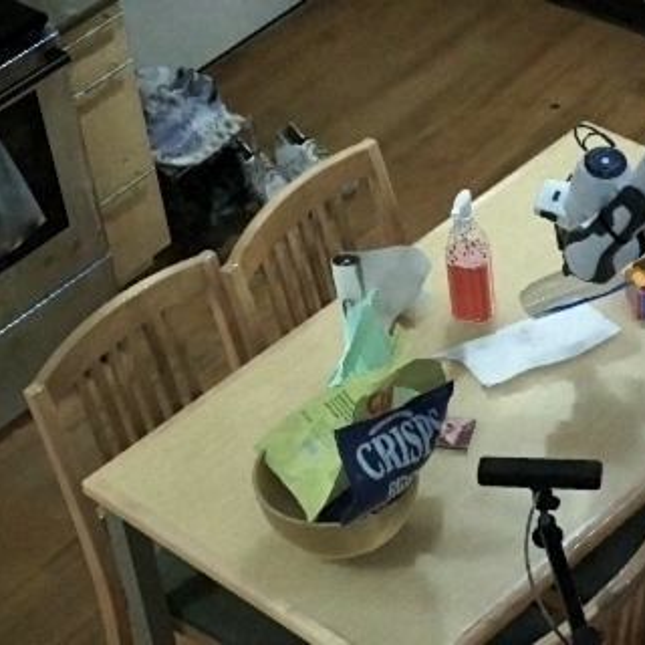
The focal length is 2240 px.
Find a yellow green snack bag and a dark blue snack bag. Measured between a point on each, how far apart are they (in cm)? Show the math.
Yellow green snack bag: at (309, 444), depth ≈ 354.8 cm
Dark blue snack bag: at (404, 444), depth ≈ 337.4 cm
Difference in the image plane ≈ 15.1 cm
Depth difference = 354.8 - 337.4 = 17.4 cm
Straight-line distance = √(difference in the image plane² + depth difference²) = √(15.1² + 17.4²) = 23.0 cm
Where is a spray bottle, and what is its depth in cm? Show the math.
Location: (462, 281)
Edge pixels: (447, 275), (493, 270)
Size in pixels = √((493 - 447)² + (275 - 270)²) = 46 px
True size ≈ 8.1 cm
Distance from the camera = focal length · true size / size in pixels = 2240 · 8.1 / 46 = 394.4 cm
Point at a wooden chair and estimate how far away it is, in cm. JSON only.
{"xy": [87, 337], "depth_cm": 387.0}
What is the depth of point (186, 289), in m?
4.005
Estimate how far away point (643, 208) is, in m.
3.357
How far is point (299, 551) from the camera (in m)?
3.553
